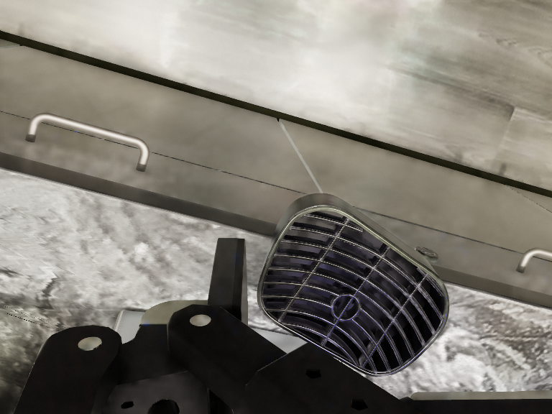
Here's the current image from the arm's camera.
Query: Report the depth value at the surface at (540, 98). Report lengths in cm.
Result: approximately 129.8 cm
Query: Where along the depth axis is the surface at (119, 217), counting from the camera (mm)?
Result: approximately 462 mm
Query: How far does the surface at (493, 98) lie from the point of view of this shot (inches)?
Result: approximately 50.8 in
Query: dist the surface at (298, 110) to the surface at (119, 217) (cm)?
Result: approximately 84.2 cm
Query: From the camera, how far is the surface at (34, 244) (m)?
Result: approximately 0.462 m
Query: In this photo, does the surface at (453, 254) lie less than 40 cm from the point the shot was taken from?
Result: no
